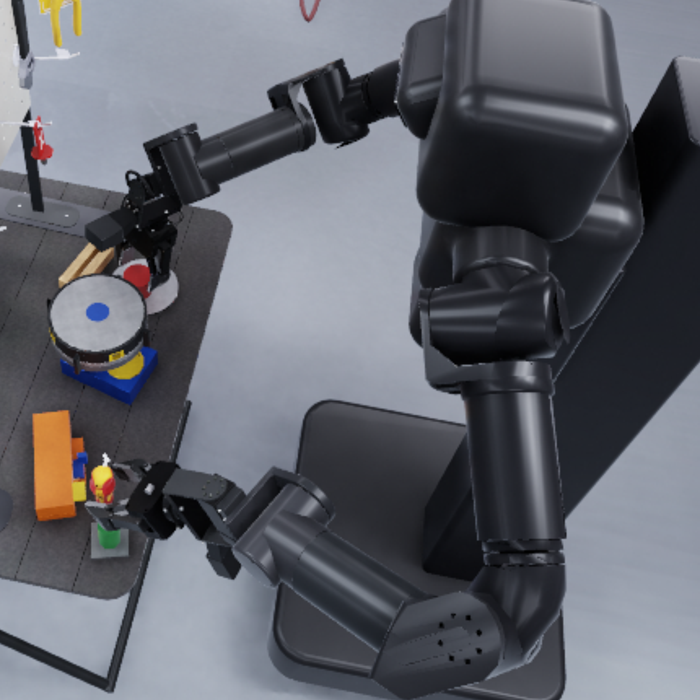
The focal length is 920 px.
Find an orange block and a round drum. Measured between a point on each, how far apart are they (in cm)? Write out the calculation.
Orange block: pixel (61, 487), depth ≈ 135.2 cm
Round drum: pixel (109, 373), depth ≈ 148.0 cm
Gap across the image ≈ 15.8 cm
Depth gap = 148.0 - 135.2 = 12.8 cm
Total distance = √(gap across the image² + depth gap²) = √(15.8² + 12.8²) = 20.3 cm
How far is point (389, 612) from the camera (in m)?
0.91
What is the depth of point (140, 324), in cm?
141.4
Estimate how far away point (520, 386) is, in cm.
88.7
